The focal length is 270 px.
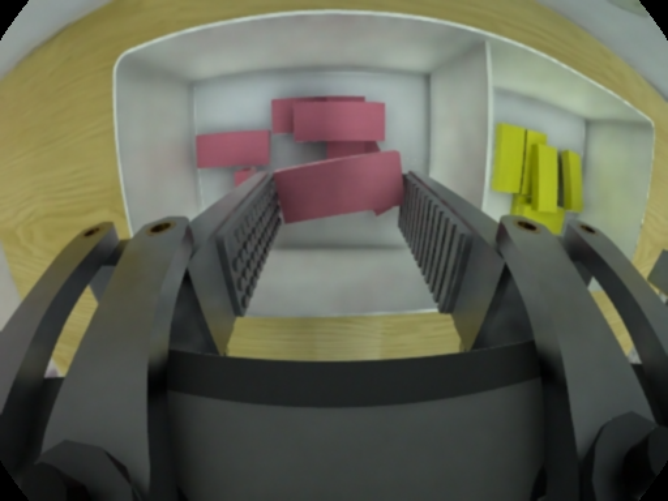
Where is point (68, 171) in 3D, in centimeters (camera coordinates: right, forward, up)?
(-22.5, 14.4, 6.7)

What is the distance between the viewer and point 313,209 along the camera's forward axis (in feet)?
0.321

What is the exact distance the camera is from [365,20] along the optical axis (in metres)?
0.070

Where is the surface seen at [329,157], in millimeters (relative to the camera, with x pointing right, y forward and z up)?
(-2, 137, 49)

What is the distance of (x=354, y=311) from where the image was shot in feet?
0.363

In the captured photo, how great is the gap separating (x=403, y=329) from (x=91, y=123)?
0.297 metres

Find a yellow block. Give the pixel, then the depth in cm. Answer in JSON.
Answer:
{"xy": [568, 155], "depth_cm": 13.7}

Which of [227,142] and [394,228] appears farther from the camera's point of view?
[394,228]

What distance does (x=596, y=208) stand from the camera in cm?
13.9

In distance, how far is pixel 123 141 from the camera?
0.268 ft

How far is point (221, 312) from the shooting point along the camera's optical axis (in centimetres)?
5.2

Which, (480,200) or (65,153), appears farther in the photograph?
(65,153)

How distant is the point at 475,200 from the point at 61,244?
1.085 feet

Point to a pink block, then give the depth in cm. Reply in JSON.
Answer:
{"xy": [312, 189], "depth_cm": 9.5}

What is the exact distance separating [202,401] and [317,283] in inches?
4.44

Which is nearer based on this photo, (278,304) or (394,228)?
(278,304)

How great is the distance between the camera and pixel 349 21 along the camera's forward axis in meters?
0.072

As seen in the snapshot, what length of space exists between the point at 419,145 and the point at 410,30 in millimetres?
79

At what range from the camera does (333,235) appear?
17.0 cm
